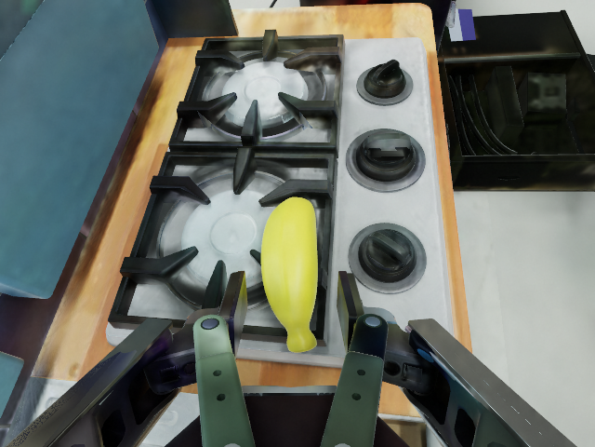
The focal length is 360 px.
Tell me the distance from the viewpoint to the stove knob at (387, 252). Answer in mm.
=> The stove knob at (387, 252) has a depth from the camera of 222 mm.
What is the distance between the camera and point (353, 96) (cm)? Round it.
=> The depth of point (353, 96) is 31 cm.
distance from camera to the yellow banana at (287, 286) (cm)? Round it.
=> Along the camera's viewing axis, the yellow banana at (287, 286) is 19 cm out.
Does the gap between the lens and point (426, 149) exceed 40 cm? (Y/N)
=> N
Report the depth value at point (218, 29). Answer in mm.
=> Point (218, 29) appears at a camera distance of 386 mm.
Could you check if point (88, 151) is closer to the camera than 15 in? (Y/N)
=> Y
